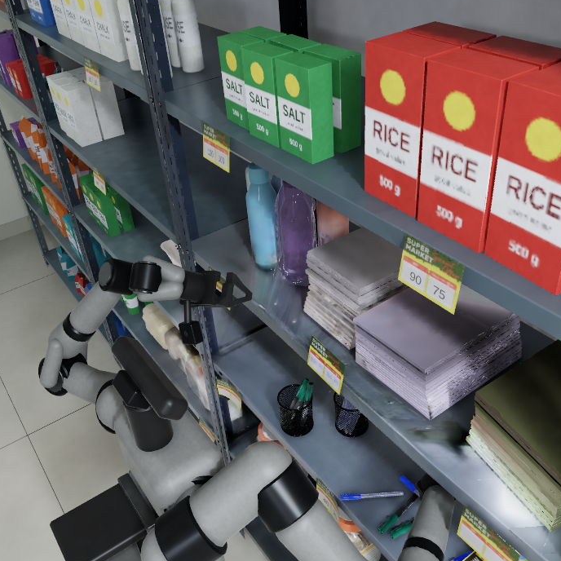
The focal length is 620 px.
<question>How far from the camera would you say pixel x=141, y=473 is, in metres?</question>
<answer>Pixel x=141, y=473 lies at roughly 0.95 metres from the camera.</answer>
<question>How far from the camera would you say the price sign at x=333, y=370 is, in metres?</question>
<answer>The price sign at x=333, y=370 lies at roughly 1.15 metres from the camera.</answer>
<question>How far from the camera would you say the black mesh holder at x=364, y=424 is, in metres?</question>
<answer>The black mesh holder at x=364, y=424 lies at roughly 1.51 metres from the camera.</answer>
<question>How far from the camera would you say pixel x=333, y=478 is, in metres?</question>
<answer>Pixel x=333, y=478 lies at roughly 1.43 metres from the camera.</answer>
